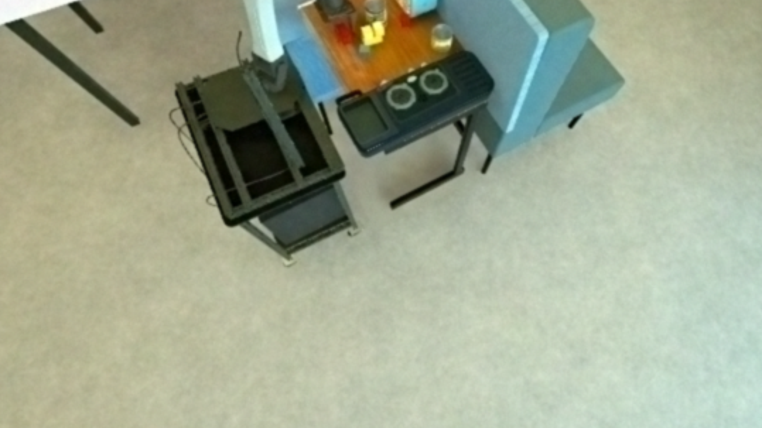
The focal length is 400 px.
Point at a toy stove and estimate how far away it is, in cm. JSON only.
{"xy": [446, 96], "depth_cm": 121.2}
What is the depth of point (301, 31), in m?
1.59
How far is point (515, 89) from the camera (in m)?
1.18
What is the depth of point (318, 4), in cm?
124.5
